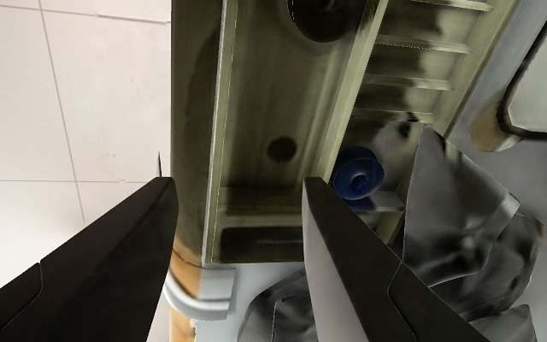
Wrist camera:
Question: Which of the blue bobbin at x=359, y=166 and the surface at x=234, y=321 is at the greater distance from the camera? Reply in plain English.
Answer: Given the blue bobbin at x=359, y=166 and the surface at x=234, y=321, the farther one from the lens is the surface at x=234, y=321.

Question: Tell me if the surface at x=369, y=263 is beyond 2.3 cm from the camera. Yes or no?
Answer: Yes.

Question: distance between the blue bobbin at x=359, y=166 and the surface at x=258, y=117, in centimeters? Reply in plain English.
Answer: Between the blue bobbin at x=359, y=166 and the surface at x=258, y=117, the distance is 4.4 cm.

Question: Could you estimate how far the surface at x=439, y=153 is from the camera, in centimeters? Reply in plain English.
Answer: The surface at x=439, y=153 is at a depth of 11.8 cm.

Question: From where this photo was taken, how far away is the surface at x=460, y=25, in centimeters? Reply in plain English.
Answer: The distance between the lens and the surface at x=460, y=25 is 12.4 cm.

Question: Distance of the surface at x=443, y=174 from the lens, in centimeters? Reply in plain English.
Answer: From the look of it, the surface at x=443, y=174 is 12.3 cm from the camera.

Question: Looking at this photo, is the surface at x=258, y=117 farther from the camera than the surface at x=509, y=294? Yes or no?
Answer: No.

